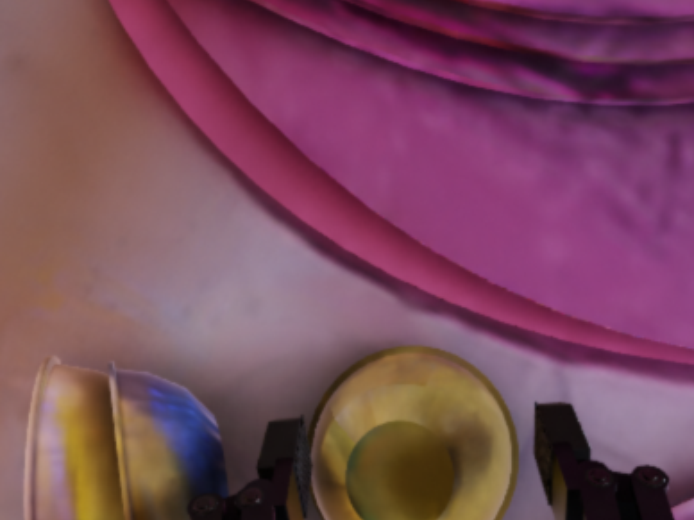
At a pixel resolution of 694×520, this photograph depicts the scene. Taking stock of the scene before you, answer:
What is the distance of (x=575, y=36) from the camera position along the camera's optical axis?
0.184 metres

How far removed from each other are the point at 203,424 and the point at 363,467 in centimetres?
4.2

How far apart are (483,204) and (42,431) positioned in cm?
12.5

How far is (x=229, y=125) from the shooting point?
216mm

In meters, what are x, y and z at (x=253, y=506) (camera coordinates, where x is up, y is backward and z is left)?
(-0.052, -0.146, 0.019)

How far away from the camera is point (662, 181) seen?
19.2 centimetres

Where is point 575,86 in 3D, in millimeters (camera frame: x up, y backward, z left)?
(47, -189, -62)

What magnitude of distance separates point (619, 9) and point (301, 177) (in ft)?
0.317

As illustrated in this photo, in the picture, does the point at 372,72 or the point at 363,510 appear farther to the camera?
the point at 372,72

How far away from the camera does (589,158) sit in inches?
7.67

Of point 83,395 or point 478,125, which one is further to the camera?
point 478,125

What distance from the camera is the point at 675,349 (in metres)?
0.191

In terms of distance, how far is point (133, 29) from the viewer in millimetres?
223

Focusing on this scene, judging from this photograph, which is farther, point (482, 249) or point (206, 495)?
point (482, 249)

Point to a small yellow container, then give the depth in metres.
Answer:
(449, 478), 0.167 metres

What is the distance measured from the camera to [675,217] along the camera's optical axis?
0.190 meters

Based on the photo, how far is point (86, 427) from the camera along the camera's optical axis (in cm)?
16.5
